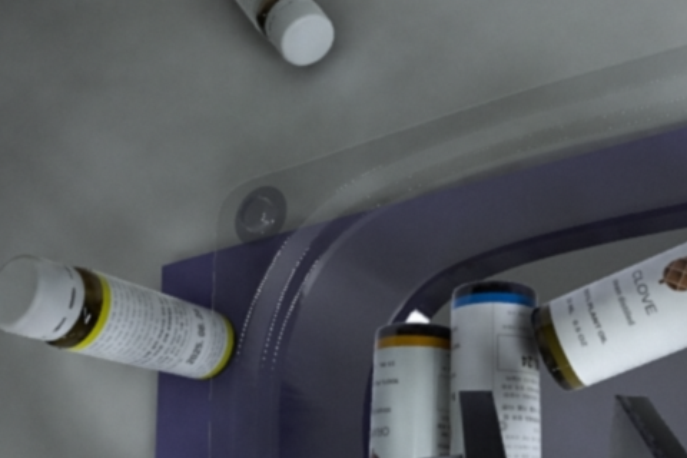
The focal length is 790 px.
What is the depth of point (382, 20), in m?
0.287
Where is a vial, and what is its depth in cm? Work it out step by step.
Pixel: (657, 301)
Edges: (648, 259), (686, 347)
Size in pixels = √((686 - 648)² + (347 - 259)²) = 96 px
Actual size ≈ 2.3 cm
Depth = focal length × actual size / size in pixels = 790 × 2.3 / 96 = 18.9 cm
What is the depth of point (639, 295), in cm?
19.0
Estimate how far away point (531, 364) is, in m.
0.206
